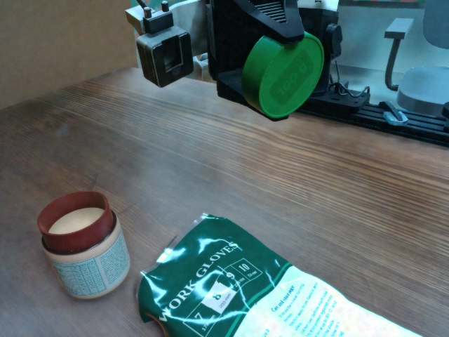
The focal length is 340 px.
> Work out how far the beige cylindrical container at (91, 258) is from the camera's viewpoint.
~28.6 cm
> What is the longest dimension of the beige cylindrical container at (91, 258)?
~10.0 cm
